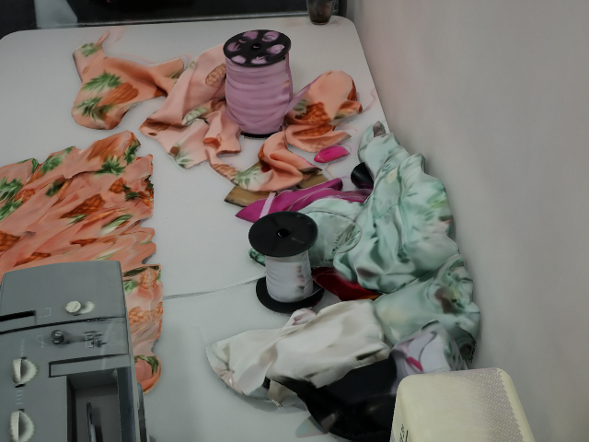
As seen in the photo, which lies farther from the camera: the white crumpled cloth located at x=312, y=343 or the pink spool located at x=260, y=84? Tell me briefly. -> The farther one is the pink spool.
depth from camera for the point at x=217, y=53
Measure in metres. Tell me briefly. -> 1.573 m.
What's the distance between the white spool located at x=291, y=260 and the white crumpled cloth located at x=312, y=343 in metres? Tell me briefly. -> ~0.137 m
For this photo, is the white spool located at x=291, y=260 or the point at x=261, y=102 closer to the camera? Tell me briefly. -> I'd say the white spool located at x=291, y=260.
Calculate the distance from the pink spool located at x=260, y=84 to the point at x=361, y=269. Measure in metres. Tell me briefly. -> It comes to 0.428 m.
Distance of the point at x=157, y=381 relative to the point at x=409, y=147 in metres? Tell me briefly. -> Close to 0.567 m.
